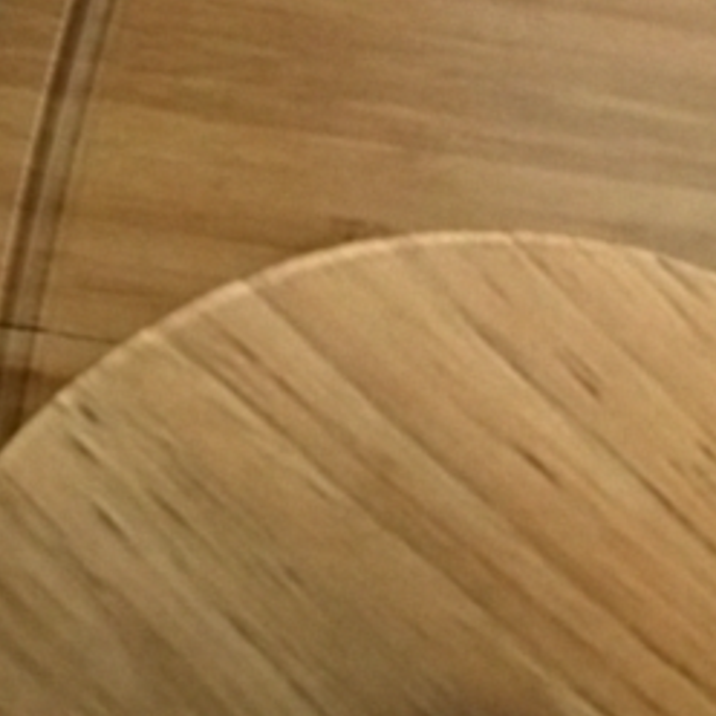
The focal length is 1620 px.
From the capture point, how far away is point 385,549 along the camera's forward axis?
7.22 inches

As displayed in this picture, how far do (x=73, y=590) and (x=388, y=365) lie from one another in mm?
43

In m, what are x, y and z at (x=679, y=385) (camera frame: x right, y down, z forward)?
(0.036, 0.003, 0.182)

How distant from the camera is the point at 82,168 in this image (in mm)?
306

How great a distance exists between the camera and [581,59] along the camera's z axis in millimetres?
301

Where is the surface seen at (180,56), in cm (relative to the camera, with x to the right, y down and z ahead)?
(-3.3, -5.7, 30.5)

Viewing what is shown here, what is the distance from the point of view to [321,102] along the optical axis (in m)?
0.304

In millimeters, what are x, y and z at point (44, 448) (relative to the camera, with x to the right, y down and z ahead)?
(-35, 10, 184)

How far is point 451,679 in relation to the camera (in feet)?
0.602

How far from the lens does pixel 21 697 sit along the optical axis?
7.28 inches

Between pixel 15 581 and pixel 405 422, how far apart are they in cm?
4.7

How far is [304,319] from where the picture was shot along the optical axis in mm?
183

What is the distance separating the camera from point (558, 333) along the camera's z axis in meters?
0.182

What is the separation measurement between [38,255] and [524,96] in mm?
96

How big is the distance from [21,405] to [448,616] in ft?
0.478

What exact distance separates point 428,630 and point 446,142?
0.456ft

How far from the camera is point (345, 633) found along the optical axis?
18.4 cm
